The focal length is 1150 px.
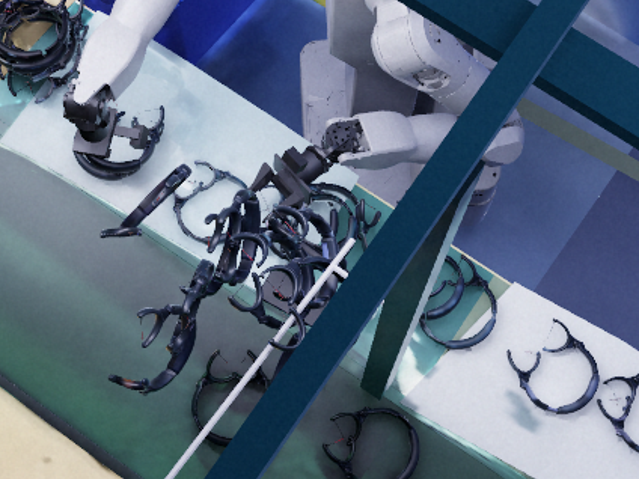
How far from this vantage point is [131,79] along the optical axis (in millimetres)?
2198

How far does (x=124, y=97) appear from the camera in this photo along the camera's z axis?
2539mm

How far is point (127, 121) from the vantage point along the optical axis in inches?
99.30

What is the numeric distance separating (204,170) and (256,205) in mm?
487

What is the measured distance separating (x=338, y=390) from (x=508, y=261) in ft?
3.36

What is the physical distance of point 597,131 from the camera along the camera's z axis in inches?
131.73

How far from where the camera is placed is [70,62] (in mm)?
2561

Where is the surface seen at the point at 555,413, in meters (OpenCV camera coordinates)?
(0.479, 0.353, 2.347)

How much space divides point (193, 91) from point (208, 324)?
1.725ft

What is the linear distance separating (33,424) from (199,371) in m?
0.34

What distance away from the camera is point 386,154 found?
7.369ft

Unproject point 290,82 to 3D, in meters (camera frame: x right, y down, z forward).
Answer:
(-0.087, -0.463, 3.377)

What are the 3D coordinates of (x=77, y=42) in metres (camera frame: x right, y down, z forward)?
(-0.526, -0.428, 2.509)

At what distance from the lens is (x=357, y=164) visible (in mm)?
2250

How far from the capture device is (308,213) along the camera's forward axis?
6.349 ft

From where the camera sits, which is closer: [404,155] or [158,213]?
[404,155]

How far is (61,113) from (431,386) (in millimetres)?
991

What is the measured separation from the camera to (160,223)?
245.6 centimetres

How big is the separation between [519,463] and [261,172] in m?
0.78
